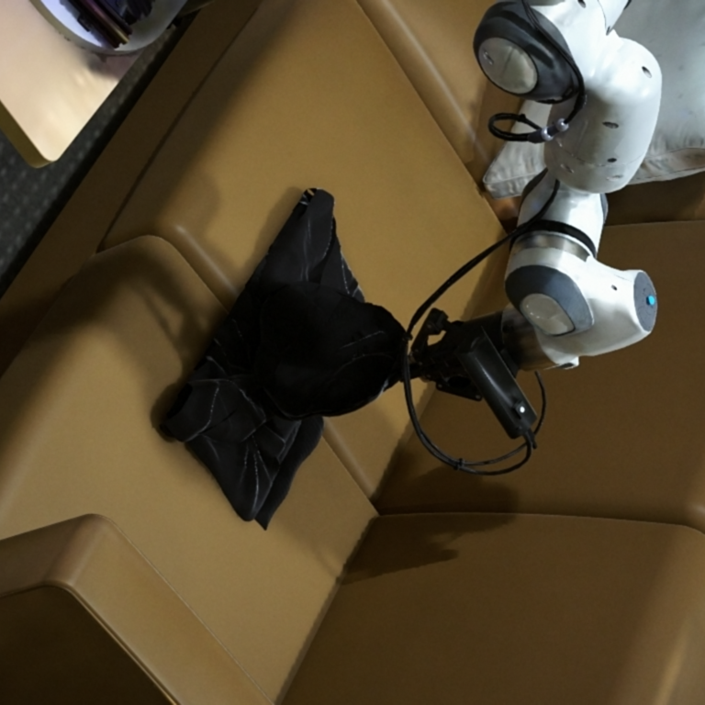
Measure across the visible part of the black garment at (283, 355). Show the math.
Real size ≈ 20.0 cm
Edge pixels: (225, 318), (364, 406)
Size in pixels = √((364 - 225)² + (406 - 318)²) = 165 px
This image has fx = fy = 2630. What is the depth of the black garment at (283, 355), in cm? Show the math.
Distance from the camera = focal length × real size / size in pixels = 2630 × 20.0 / 165 = 318.8 cm
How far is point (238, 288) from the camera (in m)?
3.28
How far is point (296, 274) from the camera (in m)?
3.28
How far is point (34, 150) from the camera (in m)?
2.62
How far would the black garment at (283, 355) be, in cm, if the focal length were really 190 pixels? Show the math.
Distance from the camera = focal length × real size / size in pixels = 190 × 20.0 / 165 = 23.0 cm
